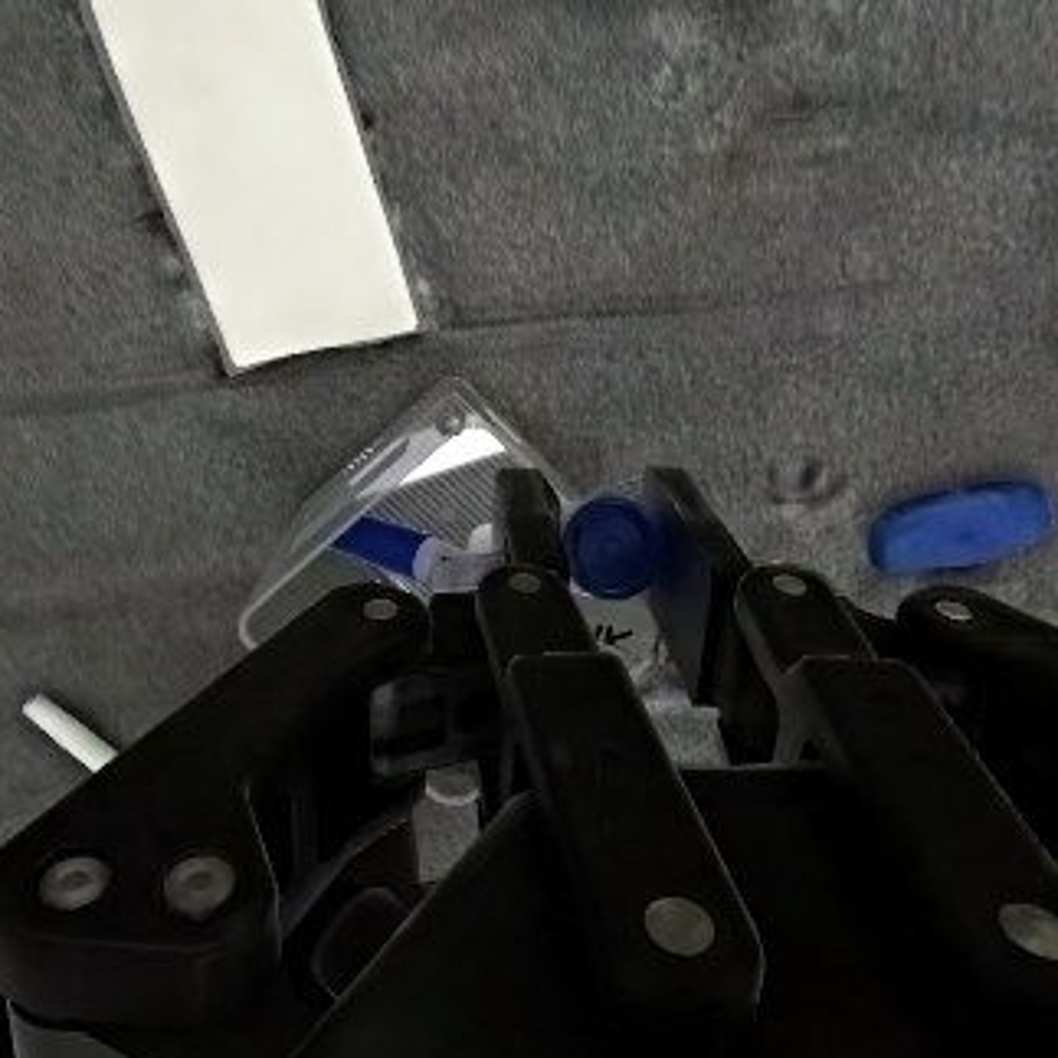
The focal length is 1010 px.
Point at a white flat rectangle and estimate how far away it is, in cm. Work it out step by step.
Position in the image: (257, 227)
Edge pixels: (144, 165), (356, 102)
Size in the image = √((356 − 144)² + (165 − 102)²) = 221 px
Actual size ≈ 7.0 cm
Distance from the camera = focal length × actual size / size in the image = 1010 × 7.0 / 221 = 32.0 cm
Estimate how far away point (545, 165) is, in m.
0.33
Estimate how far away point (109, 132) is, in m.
0.32
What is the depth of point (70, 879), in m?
0.08
